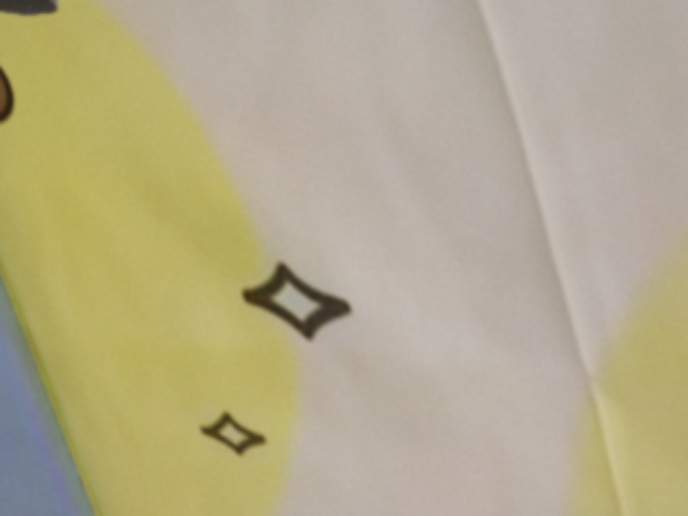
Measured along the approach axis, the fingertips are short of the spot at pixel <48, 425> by 0.20m.
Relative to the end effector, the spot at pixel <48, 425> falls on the left.
